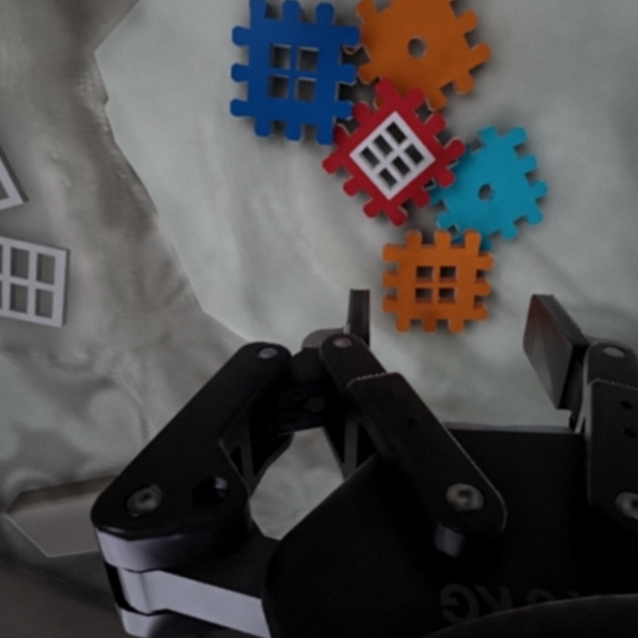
Operator: I'm trying to tell which is farther from the camera, the blue block at (x=328, y=45) or the teal block at (x=474, y=214).
Robot: teal block
Operator: I'm trying to tell which is farther from the camera, point (x=415, y=624) or the red block at (x=420, y=195).
Robot: red block at (x=420, y=195)
Operator: I wonder if point (x=63, y=77) is further away from the camera than point (x=66, y=328).
Robot: no
Operator: Given 10 inches, is the orange block at (x=411, y=259) nearer the camera than that?
Robot: yes
Operator: Is point (x=389, y=169) out past 4.3 inches from the camera?
Robot: yes
Operator: What depth does the camera see point (x=180, y=32) at in inches?
Robot: 7
